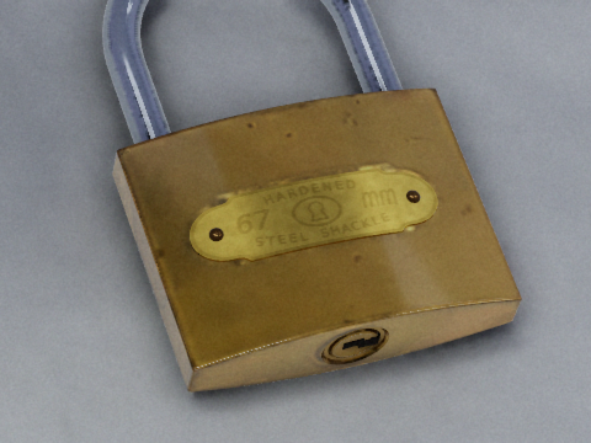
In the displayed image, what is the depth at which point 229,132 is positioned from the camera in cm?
59.5

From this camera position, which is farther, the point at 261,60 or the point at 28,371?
the point at 261,60

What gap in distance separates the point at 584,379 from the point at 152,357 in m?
0.085

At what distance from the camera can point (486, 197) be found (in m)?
0.619

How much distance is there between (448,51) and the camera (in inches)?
25.08

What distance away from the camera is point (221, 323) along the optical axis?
575 mm

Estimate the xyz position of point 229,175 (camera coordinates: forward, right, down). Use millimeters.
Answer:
(590, -13, -9)

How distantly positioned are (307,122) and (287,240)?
28 mm

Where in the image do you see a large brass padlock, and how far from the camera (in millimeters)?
(277, 243), 582 millimeters

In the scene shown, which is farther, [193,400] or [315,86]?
[315,86]

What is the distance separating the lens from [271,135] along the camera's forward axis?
59.5cm

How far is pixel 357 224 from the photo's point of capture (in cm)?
58.7

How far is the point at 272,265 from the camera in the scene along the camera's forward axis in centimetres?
58.0

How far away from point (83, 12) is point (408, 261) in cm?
9.1

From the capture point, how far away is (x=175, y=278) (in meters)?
0.579

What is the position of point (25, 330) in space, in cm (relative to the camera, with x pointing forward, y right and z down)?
(58.4, -5.1, 2.1)

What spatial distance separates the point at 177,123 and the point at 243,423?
2.69 inches
